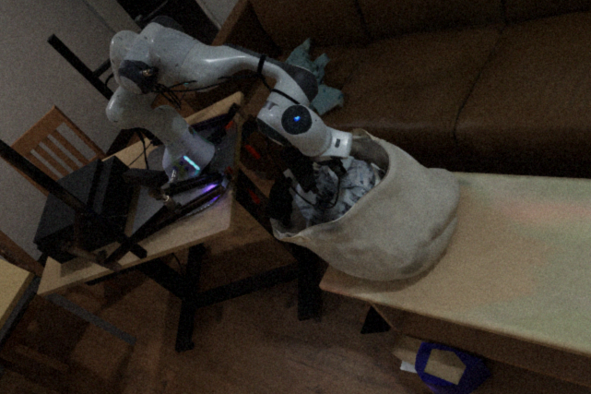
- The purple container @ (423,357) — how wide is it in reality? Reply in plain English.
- It measures about 0.16 metres.
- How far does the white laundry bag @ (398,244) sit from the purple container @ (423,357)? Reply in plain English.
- It comes to 0.53 metres.
